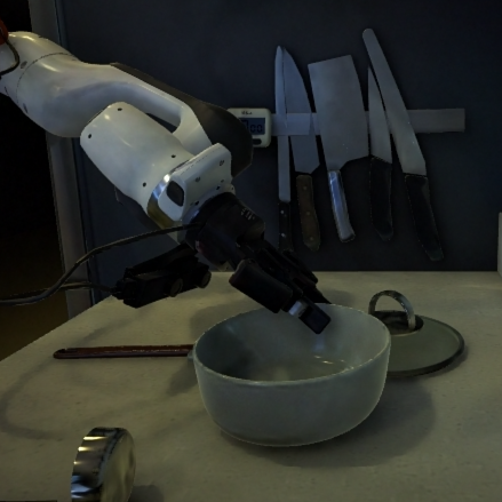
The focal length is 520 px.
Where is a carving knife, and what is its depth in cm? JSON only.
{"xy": [380, 120], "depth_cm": 85.1}
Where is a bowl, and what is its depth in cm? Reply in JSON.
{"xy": [328, 384], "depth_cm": 39.6}
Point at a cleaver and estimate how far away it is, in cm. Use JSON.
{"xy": [340, 132], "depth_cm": 86.2}
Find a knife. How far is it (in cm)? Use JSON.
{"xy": [388, 87], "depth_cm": 83.8}
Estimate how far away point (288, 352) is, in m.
0.560
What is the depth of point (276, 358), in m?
0.556
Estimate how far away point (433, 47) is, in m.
0.828
